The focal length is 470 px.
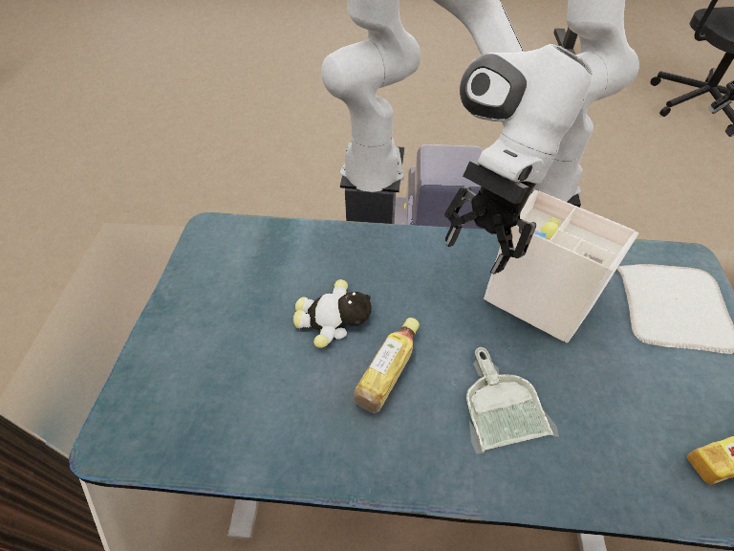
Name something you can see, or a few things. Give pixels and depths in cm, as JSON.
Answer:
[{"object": "yellow snack package", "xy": [712, 467], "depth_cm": 82.4}, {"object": "white cloth", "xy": [648, 282], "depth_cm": 113.1}, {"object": "dustpan", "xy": [509, 401], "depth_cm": 92.9}, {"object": "tea bottle", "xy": [382, 370], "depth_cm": 92.8}]

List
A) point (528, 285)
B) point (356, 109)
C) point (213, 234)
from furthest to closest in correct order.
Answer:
1. point (213, 234)
2. point (356, 109)
3. point (528, 285)

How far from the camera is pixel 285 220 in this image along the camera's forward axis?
1276mm

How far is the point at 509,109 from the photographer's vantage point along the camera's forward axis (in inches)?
26.80

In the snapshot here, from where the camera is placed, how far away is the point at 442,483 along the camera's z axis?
0.85 metres

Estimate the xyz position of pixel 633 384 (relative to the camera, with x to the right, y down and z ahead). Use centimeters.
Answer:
(54.5, 22.2, 97.1)

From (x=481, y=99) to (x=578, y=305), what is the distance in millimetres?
473

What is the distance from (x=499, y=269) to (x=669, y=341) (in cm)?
52.7

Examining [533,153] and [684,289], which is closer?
[533,153]

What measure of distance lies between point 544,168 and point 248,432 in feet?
2.31

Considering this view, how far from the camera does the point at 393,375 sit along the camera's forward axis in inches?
36.48

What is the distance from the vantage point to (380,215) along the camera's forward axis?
1412 millimetres

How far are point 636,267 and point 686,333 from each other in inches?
7.64

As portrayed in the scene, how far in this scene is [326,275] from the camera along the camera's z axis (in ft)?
3.79

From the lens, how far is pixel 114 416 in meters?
0.93

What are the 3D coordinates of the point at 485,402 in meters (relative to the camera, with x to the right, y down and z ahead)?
(0.231, 0.248, 0.928)

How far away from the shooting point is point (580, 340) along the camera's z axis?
1.04 metres

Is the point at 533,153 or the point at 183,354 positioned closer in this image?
the point at 533,153
